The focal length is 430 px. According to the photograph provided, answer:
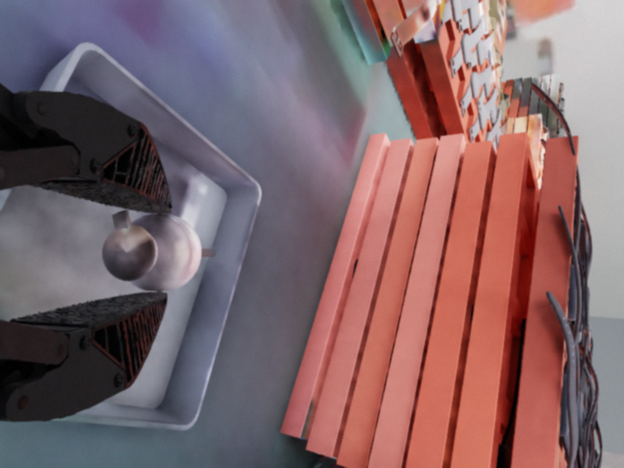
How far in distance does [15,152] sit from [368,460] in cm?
31.9

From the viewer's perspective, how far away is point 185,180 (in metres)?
0.276

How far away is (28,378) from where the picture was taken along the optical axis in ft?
0.356

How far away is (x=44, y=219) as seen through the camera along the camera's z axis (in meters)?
0.204

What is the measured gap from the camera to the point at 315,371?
379 millimetres

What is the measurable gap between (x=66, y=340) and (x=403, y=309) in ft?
0.983

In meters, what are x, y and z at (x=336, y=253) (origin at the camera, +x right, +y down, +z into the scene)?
(0.025, 0.020, 0.443)

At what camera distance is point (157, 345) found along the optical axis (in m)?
0.257

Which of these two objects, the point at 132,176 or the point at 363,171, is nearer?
the point at 132,176

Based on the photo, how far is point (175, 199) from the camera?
0.883ft

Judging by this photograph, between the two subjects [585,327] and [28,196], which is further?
[585,327]

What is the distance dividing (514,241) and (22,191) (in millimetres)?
345

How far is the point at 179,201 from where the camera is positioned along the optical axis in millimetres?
272

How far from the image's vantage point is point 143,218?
0.191 m

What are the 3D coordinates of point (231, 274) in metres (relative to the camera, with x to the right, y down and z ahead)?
(-0.052, 0.026, 0.280)

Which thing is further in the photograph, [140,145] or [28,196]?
[28,196]

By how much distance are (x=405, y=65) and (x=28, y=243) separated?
1.621 feet

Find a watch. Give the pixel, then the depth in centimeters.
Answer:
[573, 361], 28.9 centimeters
